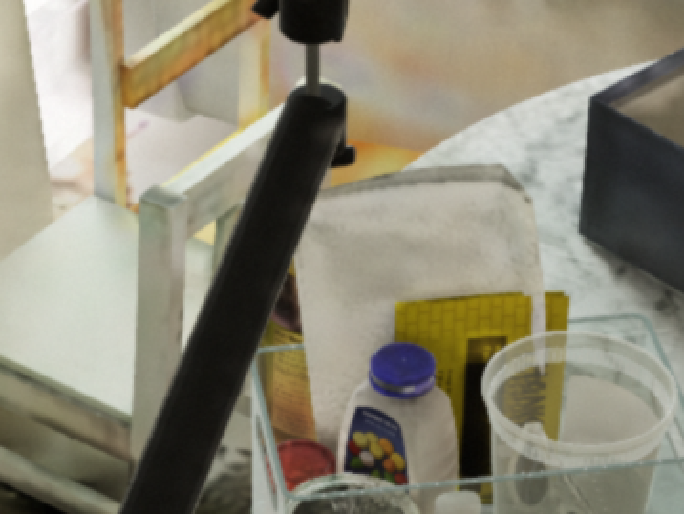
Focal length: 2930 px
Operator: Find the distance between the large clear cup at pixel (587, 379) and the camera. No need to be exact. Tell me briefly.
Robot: 1.8 metres, roughly.
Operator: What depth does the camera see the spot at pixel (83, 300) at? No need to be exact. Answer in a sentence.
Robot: The depth is 2.8 metres.
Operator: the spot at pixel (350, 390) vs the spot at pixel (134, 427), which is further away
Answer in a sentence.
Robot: It would be the spot at pixel (134, 427).
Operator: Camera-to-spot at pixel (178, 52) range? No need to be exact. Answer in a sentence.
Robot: It's about 3.0 metres away.
